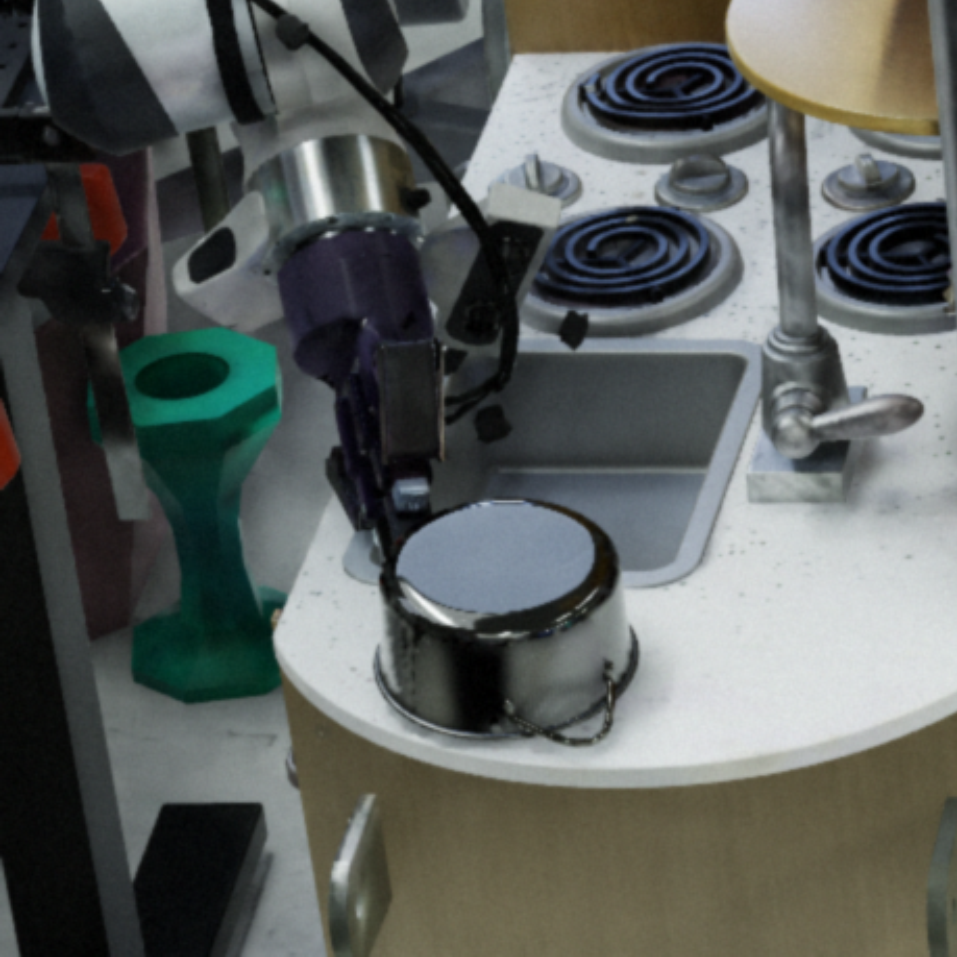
The photo places the hob knob at [709, 167] at a depth of 340 centimetres.
The real width of the silver pot at [536, 580] is roughly 13 centimetres.
From the lens, the tap spout at [789, 259] is about 307 centimetres away.
The silver pot at [536, 580] lies at roughly 292 centimetres from the camera.
